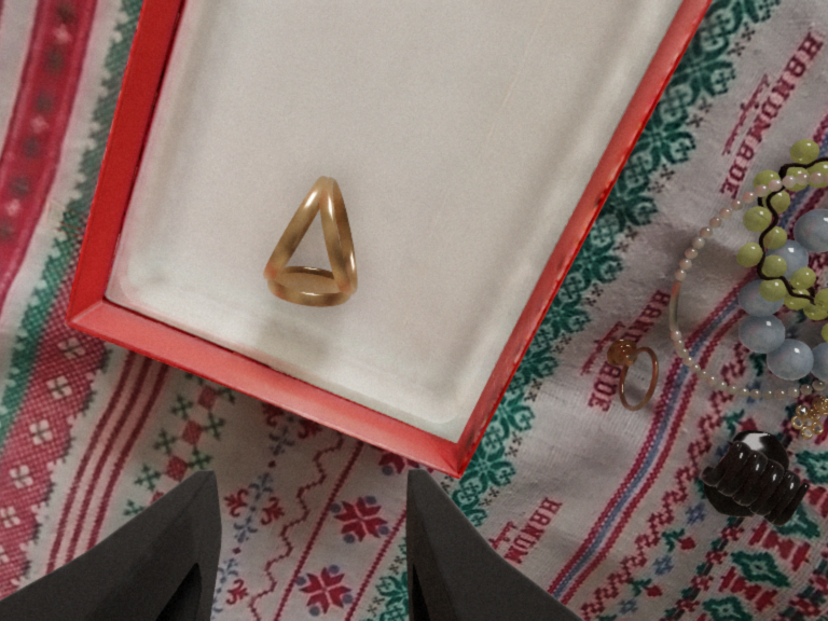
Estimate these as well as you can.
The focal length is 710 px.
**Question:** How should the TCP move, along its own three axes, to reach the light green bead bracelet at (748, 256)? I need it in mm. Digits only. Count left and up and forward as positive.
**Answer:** [-110, 11, 84]

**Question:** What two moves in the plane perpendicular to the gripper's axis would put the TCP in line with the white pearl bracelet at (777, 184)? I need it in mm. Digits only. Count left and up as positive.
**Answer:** [-111, 30]

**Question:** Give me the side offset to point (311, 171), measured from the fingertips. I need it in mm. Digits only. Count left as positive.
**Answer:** 4

